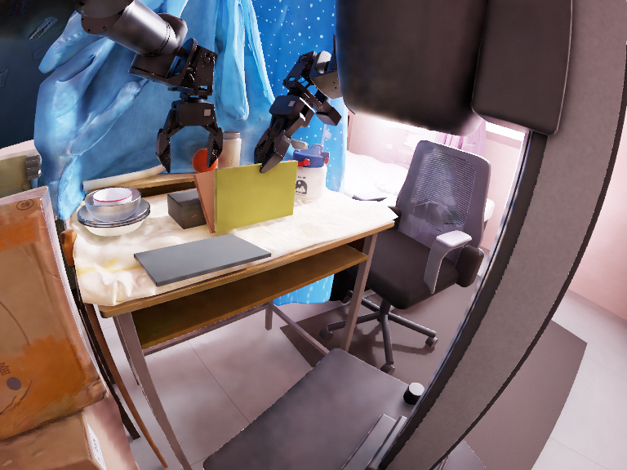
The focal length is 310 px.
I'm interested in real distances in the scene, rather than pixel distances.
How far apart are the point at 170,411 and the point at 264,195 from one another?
87.3 cm

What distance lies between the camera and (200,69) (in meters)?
0.50

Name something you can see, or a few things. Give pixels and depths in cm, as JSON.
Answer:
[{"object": "black case", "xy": [178, 208], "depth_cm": 59.7}, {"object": "green book", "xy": [276, 192], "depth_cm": 67.3}]

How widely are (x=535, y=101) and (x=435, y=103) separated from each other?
0.315 ft

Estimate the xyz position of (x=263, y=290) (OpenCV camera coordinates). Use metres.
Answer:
(-0.108, 0.121, 0.653)

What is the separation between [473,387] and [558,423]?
125.5 centimetres

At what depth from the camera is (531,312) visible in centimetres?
27.1

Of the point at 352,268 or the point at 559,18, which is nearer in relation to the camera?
the point at 559,18

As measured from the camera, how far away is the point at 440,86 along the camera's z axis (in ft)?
0.80

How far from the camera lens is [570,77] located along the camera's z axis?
18.7 cm

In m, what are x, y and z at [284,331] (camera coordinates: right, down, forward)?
(-0.136, 0.456, 1.402)

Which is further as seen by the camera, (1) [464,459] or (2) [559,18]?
(1) [464,459]

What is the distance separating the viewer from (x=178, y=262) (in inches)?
17.68

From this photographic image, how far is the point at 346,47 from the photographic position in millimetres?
268

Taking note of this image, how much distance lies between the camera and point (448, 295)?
1.82 metres

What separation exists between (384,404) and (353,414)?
0.10m

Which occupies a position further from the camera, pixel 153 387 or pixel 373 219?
pixel 373 219

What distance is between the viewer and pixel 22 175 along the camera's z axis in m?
0.36
